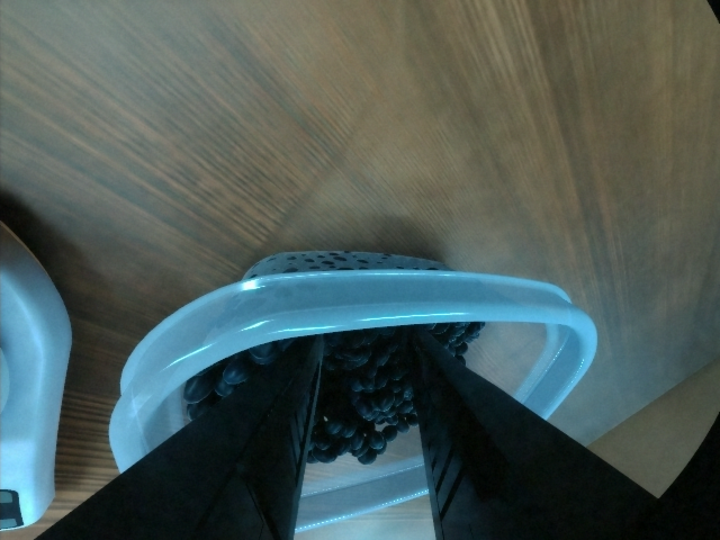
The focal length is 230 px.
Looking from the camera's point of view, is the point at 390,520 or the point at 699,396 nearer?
the point at 390,520

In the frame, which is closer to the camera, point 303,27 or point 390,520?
point 303,27

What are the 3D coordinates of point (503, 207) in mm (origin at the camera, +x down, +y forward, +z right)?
(-38, 142, 88)

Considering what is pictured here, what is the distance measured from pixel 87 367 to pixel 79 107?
0.401ft

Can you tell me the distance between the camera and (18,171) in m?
0.08

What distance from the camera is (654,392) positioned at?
1.385ft

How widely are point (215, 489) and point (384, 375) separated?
0.08 metres

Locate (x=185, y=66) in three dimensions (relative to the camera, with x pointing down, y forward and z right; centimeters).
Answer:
(-6.9, 8.0, -6.0)

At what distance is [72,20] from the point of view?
0.07m

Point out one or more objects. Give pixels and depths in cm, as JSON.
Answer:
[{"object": "clear plastic container", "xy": [230, 320], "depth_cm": 4.6}]

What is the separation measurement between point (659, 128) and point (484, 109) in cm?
13.2

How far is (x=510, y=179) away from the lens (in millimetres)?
134

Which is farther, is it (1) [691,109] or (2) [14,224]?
(1) [691,109]

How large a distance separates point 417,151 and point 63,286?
170 millimetres

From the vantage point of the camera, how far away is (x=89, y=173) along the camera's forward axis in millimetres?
86

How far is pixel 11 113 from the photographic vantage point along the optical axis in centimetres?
7.4

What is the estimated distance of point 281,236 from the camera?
0.12m

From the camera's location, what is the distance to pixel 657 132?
0.15 meters
